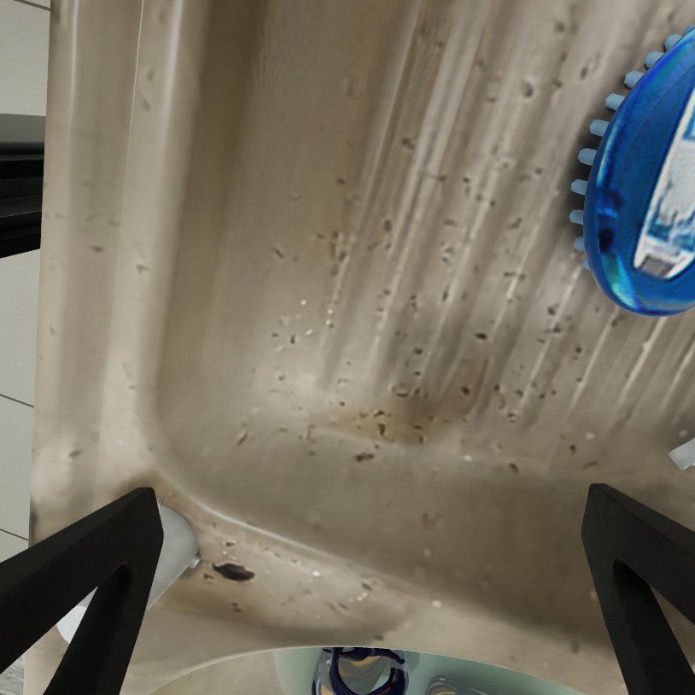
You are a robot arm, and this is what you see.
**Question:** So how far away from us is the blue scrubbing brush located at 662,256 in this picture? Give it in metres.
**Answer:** Maybe 0.202 m.

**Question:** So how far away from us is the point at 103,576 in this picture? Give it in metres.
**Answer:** Maybe 0.093 m.

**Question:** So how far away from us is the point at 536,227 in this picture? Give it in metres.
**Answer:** Maybe 0.233 m.

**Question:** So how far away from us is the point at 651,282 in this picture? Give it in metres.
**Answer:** Maybe 0.207 m.

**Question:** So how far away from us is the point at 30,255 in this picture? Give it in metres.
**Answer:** Maybe 1.293 m.

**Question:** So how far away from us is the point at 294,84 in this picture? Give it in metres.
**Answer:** Maybe 0.215 m.

